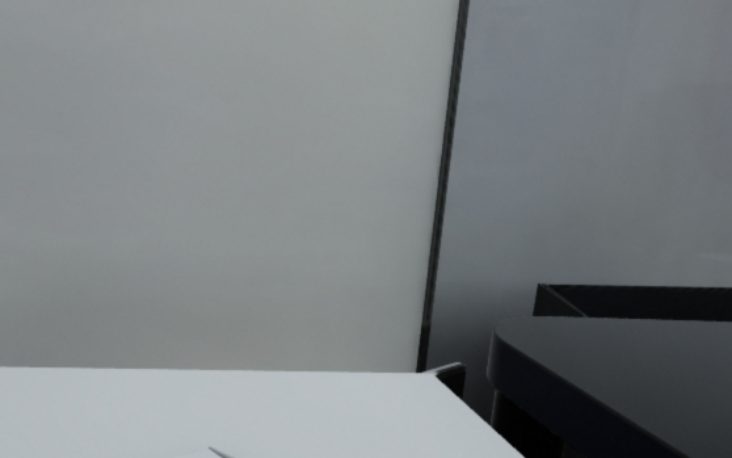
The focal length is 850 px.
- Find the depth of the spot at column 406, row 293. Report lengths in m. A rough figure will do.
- About 1.26 meters.
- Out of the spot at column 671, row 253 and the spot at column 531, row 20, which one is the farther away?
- The spot at column 671, row 253.
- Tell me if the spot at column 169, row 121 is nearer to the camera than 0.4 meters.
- No.
